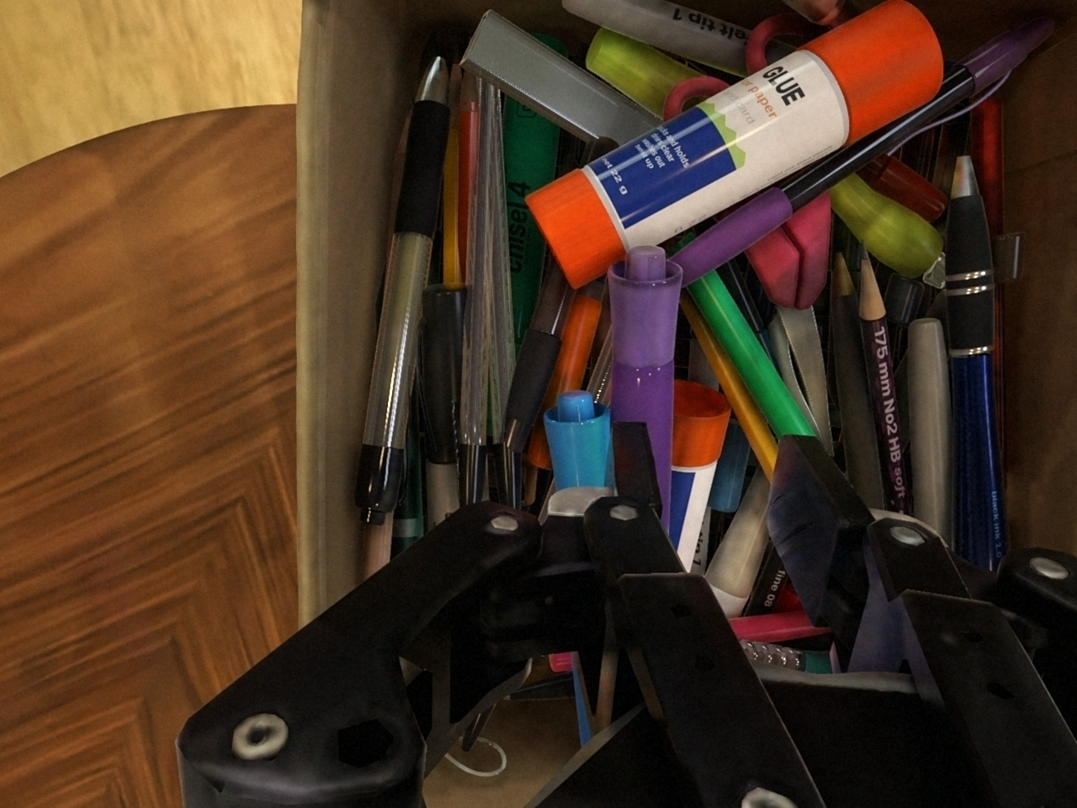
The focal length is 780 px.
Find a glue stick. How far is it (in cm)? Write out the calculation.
Location: (802, 107)
Edges: (547, 244), (839, 87)
Apparent size = √((839 − 547)² + (244 − 87)²) = 332 px
Physical size ≈ 7.9 cm
Depth = focal length × physical size ÷ apparent size = 780 × 7.9 ÷ 332 = 18.6 cm
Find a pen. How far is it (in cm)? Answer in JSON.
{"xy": [975, 63], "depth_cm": 20.7}
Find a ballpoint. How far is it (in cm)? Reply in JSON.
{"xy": [977, 473], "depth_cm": 21.3}
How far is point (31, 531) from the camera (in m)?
0.293
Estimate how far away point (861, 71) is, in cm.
18.4
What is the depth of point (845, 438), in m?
0.233
